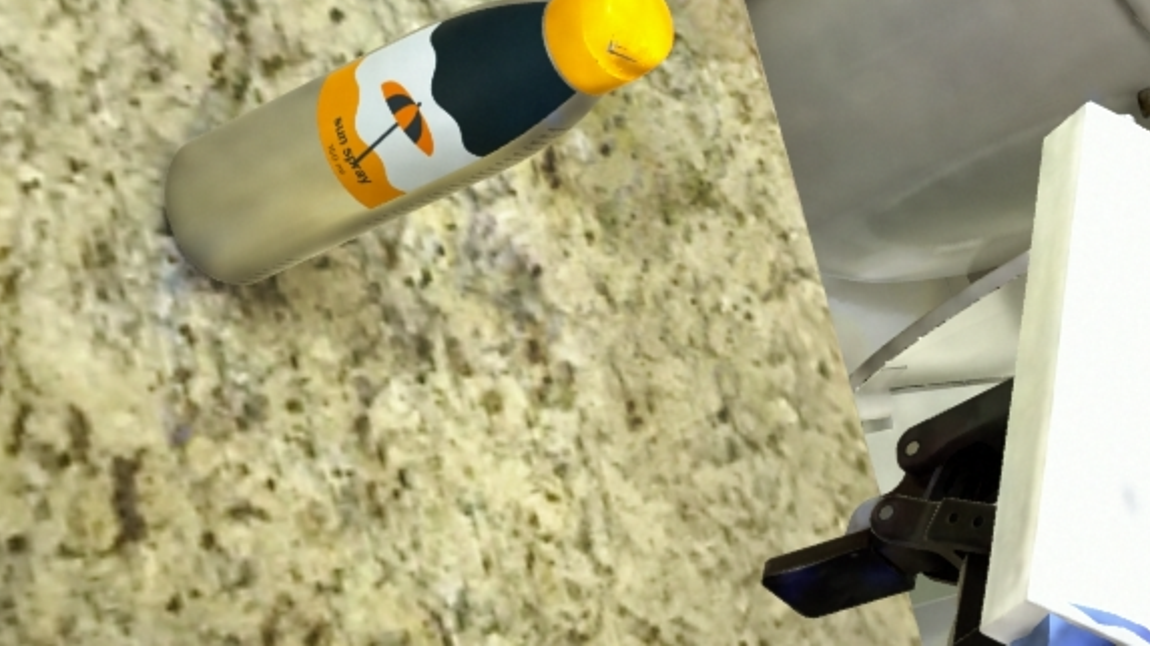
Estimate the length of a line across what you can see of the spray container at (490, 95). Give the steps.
Actual size ≈ 5.2 cm
Edge pixels: (341, 66), (411, 212)
Apparent size = √((411 − 341)² + (212 − 66)²) = 162 px
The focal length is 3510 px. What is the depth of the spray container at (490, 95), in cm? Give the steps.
Depth = focal length × actual size / apparent size = 3510 × 5.2 / 162 = 112.7 cm
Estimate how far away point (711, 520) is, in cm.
133.0
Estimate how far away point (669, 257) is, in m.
1.361
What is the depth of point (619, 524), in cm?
128.8
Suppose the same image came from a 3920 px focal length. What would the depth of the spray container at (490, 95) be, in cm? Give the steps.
Depth = focal length × actual size / apparent size = 3920 × 5.2 / 162 = 125.8 cm
